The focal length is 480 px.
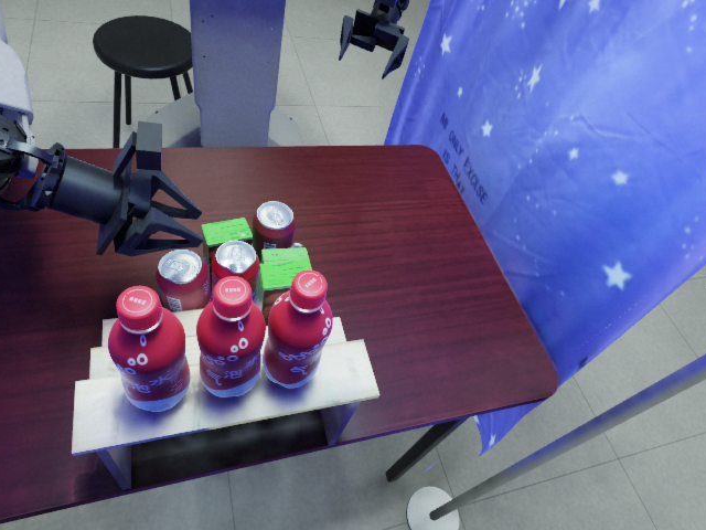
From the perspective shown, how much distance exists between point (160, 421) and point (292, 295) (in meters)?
0.194

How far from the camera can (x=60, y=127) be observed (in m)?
1.895

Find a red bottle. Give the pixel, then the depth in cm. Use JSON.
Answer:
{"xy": [221, 352], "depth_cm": 40.2}

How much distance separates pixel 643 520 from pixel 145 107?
7.718 ft

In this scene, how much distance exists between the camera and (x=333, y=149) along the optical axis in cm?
102.4

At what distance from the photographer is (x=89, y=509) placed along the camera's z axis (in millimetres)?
1182

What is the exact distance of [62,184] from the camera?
47.2 cm

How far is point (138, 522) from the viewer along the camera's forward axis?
1.186 m

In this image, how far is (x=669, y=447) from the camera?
1.621m

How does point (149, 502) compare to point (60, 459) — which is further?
point (149, 502)

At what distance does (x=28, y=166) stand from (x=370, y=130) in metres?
1.948

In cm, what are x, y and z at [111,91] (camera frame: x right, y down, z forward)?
(-102.8, -74.1, 208.0)

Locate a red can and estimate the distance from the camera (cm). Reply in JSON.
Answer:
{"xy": [190, 294], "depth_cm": 64.4}

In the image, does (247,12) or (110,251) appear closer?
(110,251)

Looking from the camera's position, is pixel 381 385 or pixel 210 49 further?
pixel 210 49

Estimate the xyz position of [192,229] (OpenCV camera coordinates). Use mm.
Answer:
(-272, -61, 824)

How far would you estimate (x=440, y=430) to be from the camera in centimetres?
103.2

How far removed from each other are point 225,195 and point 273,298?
340mm

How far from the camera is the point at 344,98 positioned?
240.9 cm
